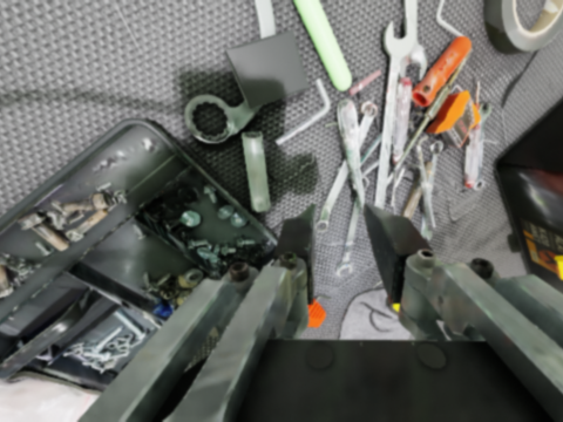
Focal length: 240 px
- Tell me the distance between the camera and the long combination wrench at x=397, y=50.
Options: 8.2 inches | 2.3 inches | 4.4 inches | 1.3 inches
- 8.2 inches
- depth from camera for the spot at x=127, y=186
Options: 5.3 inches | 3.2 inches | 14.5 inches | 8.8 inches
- 8.8 inches
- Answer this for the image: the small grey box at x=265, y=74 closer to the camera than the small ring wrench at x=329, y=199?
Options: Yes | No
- Yes
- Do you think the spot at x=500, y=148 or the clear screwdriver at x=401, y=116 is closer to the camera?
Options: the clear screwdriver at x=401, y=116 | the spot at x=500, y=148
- the clear screwdriver at x=401, y=116
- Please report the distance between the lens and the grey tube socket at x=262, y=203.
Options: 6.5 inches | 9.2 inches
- 9.2 inches
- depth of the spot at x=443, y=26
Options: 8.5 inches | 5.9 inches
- 8.5 inches
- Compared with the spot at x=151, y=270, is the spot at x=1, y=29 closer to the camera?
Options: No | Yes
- Yes
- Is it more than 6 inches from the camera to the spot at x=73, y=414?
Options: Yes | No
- Yes
